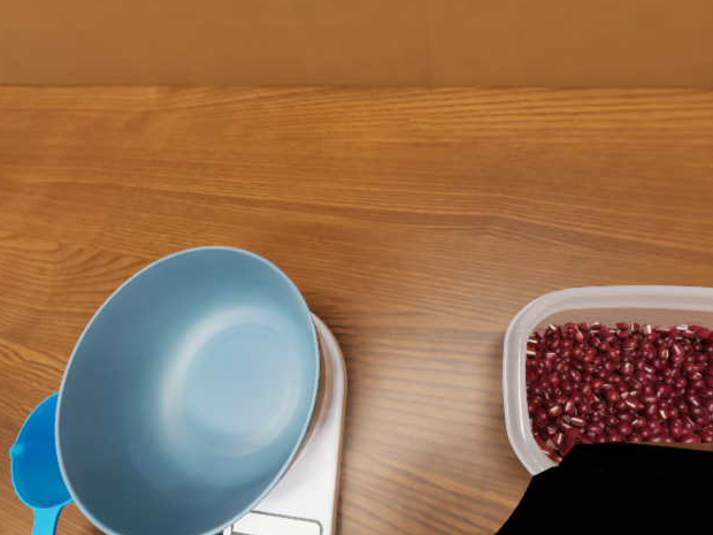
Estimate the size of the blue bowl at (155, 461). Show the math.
Actual size: about 16.3 cm
Edges: (98, 308), (275, 485)
Apparent size = sqrt((275 - 98)^2 + (485 - 308)^2) = 250 px
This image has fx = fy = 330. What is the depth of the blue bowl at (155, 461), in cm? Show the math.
Distance = focal length * actual size / apparent size = 330 * 16.3 / 250 = 21.5 cm
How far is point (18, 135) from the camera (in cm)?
49.2
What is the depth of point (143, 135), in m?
0.432
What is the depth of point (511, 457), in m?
0.233
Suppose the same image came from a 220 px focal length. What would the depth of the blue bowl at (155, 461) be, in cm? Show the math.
Distance = focal length * actual size / apparent size = 220 * 16.3 / 250 = 14.3 cm
